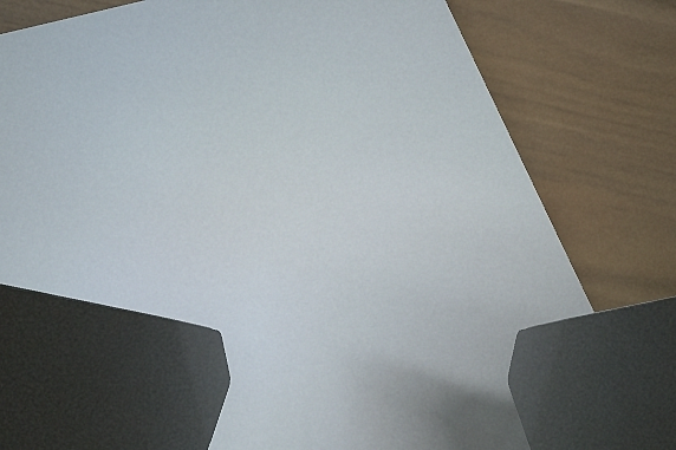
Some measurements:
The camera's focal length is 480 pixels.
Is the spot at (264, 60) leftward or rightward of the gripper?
Left, that's it.
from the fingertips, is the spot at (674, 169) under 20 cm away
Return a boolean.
True
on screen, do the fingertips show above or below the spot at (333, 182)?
The fingertips appear below the spot at (333, 182) in the picture.
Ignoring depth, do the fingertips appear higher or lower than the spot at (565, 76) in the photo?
The fingertips are lower in the photo.
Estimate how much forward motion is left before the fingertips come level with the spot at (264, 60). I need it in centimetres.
13.2 cm or so.
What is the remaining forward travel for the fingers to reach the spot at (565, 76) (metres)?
Something like 0.129 m.
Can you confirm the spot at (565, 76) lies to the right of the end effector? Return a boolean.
True
